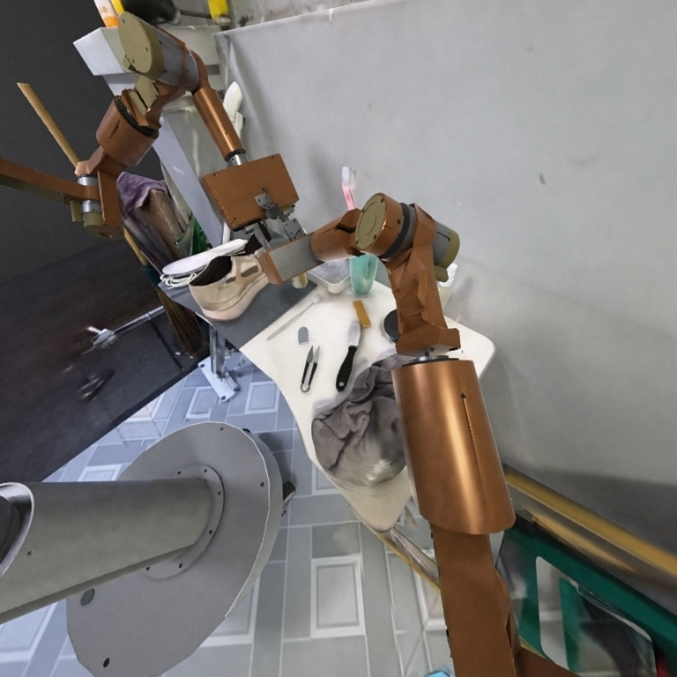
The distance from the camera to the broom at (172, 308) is 115.1 centimeters.
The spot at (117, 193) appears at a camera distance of 45.7 centimeters.
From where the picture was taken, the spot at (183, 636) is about 47.0 centimeters away.
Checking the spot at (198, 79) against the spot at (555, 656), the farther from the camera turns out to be the spot at (555, 656).
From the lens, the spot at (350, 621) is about 68.2 centimeters away.
